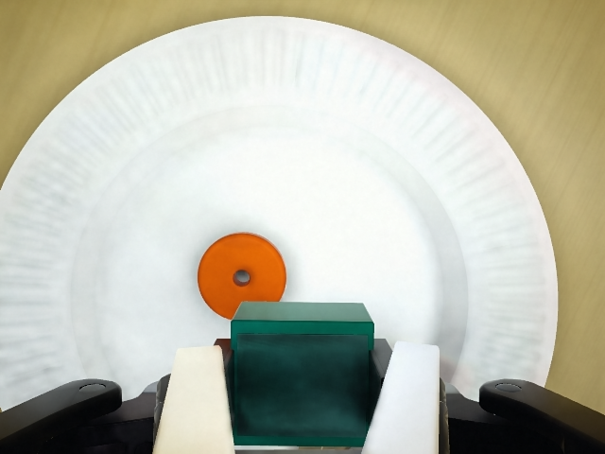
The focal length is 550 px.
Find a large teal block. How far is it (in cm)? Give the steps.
Location: (302, 382)
Endpoints: (301, 446), (302, 301)
Apparent size = sqrt((302 - 301)^2 + (446 - 301)^2) = 145 px
Physical size: about 4.2 cm
Distance = focal length * physical size / apparent size = 550 * 4.2 / 145 = 15.9 cm
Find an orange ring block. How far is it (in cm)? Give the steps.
Location: (225, 262)
Endpoints: (198, 288), (282, 257)
Apparent size = sqrt((282 - 198)^2 + (288 - 257)^2) = 90 px
Physical size: about 3.6 cm
Distance = focal length * physical size / apparent size = 550 * 3.6 / 90 = 22.0 cm
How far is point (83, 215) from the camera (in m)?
0.222
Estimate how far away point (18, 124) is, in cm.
23.0
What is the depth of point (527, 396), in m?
0.113
